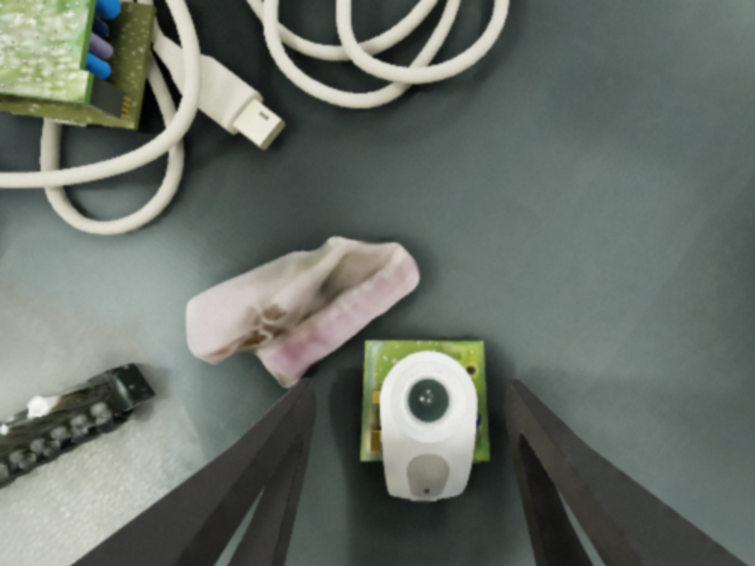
Q: Is the stacked green circuit boards at 27,59 at a distance of less than 0.081 m from the tips of the gripper fingers? Reply YES or NO.
A: NO
Q: To aim at the pale pink rag at 359,286, where should the TCP go, across and up or down? Roughly is fine.
A: left 0.02 m, then up 0.03 m
Q: If the gripper moves 0.04 m in the direction it points, is it still short of the pale pink rag at 359,286, or not? Reply YES or NO.
A: NO
